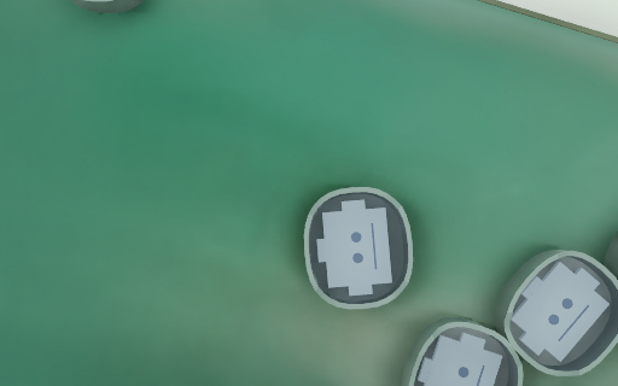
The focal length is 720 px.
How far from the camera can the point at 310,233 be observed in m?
0.175

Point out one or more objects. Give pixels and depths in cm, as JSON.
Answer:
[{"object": "grey housing", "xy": [563, 331], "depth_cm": 17.1}]

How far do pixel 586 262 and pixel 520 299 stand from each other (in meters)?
0.018

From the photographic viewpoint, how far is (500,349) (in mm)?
173

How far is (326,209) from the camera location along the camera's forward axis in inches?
6.91

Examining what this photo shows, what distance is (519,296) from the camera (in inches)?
6.83

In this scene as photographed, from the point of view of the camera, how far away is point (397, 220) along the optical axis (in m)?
0.175

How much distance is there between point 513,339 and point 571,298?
18 millimetres

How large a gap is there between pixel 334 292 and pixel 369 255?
0.49 inches

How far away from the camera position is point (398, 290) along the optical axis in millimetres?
168

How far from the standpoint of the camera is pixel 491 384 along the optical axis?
0.559 ft

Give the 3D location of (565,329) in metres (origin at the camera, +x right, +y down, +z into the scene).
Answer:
(0.061, 0.033, 0.171)

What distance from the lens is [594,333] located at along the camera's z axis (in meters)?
0.173

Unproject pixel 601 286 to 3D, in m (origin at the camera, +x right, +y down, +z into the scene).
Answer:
(0.071, 0.023, 0.173)

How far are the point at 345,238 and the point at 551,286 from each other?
1.98 inches
